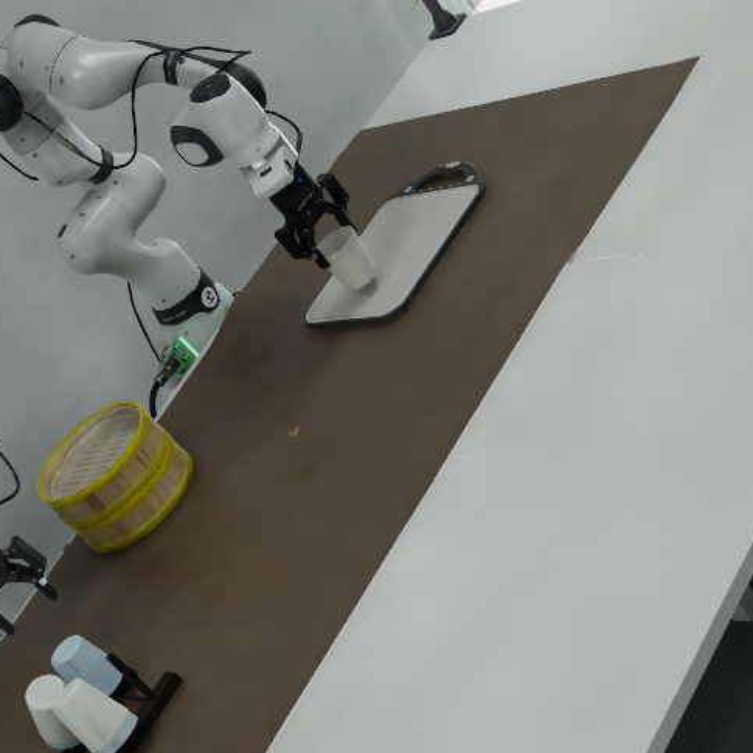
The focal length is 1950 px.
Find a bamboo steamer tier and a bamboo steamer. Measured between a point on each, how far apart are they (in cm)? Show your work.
Bamboo steamer tier: at (137, 522), depth ≈ 309.3 cm
Bamboo steamer: at (86, 513), depth ≈ 308.4 cm
Offset across the image ≈ 8.2 cm
Depth offset = 309.3 - 308.4 = 0.9 cm
Straight-line distance = √(offset across the image² + depth offset²) = √(8.2² + 0.9²) = 8.2 cm
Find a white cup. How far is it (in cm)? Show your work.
Pixel: (89, 705)
Edge pixels: (60, 693), (114, 734)
Apparent size = √((114 - 60)² + (734 - 693)²) = 68 px
Real size ≈ 9.4 cm
Depth = focal length × real size / apparent size = 1950 × 9.4 / 68 = 269.6 cm
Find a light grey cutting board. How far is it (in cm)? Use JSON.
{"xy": [430, 224], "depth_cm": 320.9}
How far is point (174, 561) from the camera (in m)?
2.991
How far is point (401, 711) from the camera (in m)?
2.389
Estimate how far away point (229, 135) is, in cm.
297.4
